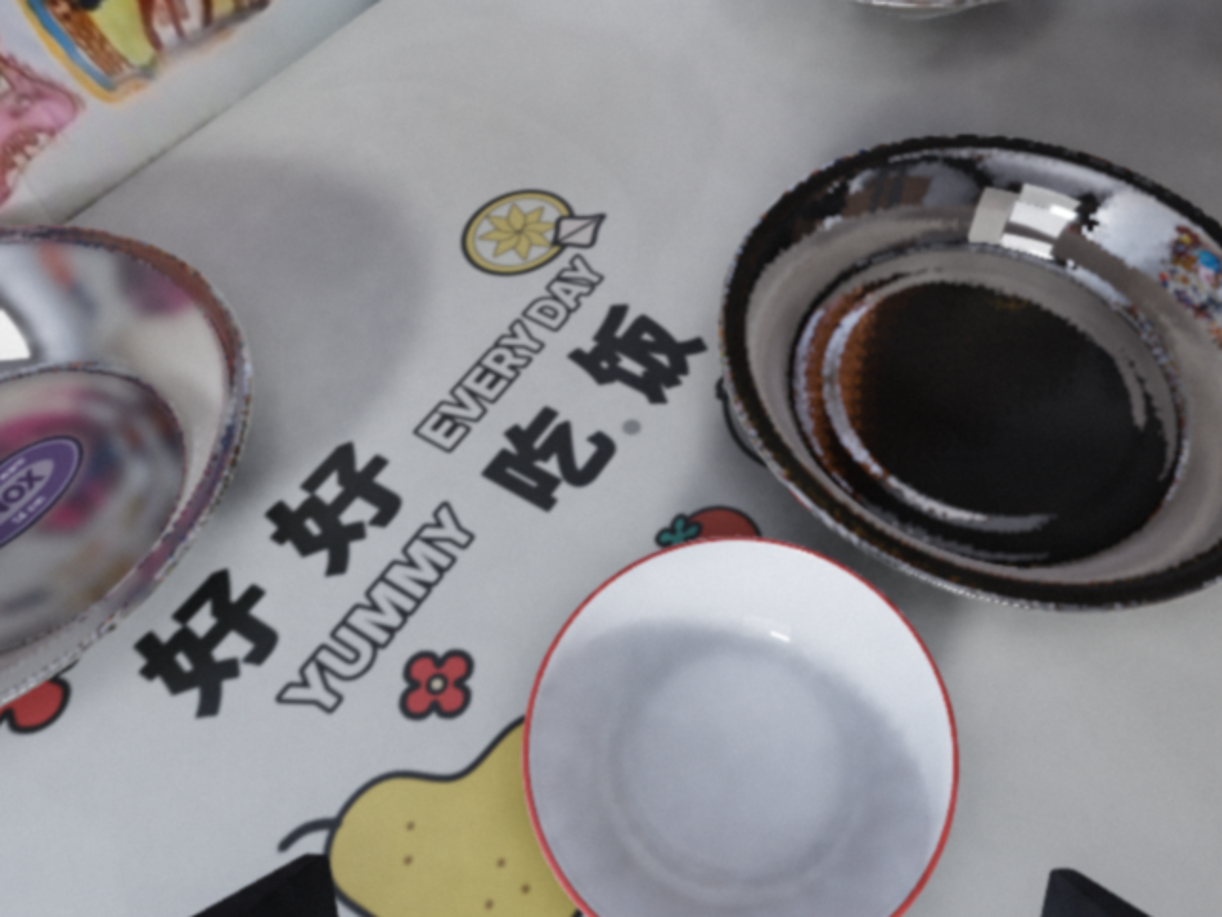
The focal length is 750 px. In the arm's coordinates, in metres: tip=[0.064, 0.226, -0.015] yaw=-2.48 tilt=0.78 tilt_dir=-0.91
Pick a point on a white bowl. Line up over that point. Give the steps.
White bowl: at (760, 709)
Spot straight below the gripper: (691, 898)
Offset right in the picture ≈ 0.016 m
Offset up in the picture ≈ 0.041 m
Picture right, in the arm's axes = (cos(yaw), sin(yaw)) = (cos(-2.48), sin(-2.48)) = (-0.789, -0.614)
Picture up, in the arm's axes = (-sin(yaw), cos(yaw)) = (0.614, -0.789)
Move = offset right × picture right + offset up × picture up = 0.016 × (-0.789, -0.614) + 0.041 × (0.614, -0.789) = (0.013, -0.042) m
Goal = tip + move = (0.064, 0.226) + (0.013, -0.042) = (0.077, 0.184) m
Length of the move = √(0.013² + (-0.042)²) = 0.044 m
Lined up already (within 0.02 m)? 0.044 ≥ 0.02, so no
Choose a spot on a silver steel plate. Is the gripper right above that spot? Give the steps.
Silver steel plate: at (6, 544)
Spot straight below the gripper: (691, 898)
Offset right in the picture ≈ -0.182 m
Offset up in the picture ≈ 0.081 m
Picture right, in the arm's axes = (cos(yaw), sin(yaw)) = (cos(-2.48), sin(-2.48)) = (-0.789, -0.614)
Picture up, in the arm's axes = (-sin(yaw), cos(yaw)) = (0.614, -0.789)
Move = offset right × picture right + offset up × picture up = -0.182 × (-0.789, -0.614) + 0.081 × (0.614, -0.789) = (0.193, 0.048) m
Goal = tip + move = (0.064, 0.226) + (0.193, 0.048) = (0.257, 0.274) m
Length of the move = √(0.193² + 0.048²) = 0.199 m
Lined up (within 0.02 m)? 0.199 ≥ 0.02, so no
